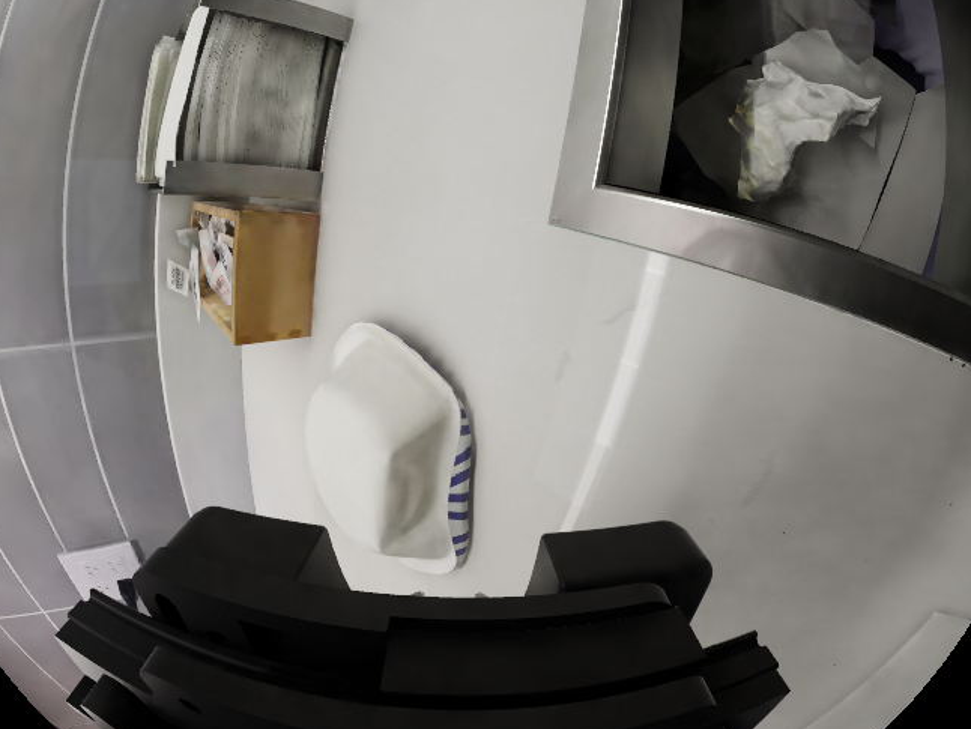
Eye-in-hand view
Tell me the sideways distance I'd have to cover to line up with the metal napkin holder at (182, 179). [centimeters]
16.0 cm to the left
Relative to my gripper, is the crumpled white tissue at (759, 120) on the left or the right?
right
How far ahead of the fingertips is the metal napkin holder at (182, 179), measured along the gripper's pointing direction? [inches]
3.7 in
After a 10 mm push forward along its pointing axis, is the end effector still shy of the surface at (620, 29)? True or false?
true
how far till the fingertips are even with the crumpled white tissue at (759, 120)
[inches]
4.2 in
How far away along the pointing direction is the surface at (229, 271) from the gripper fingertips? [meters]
0.138 m
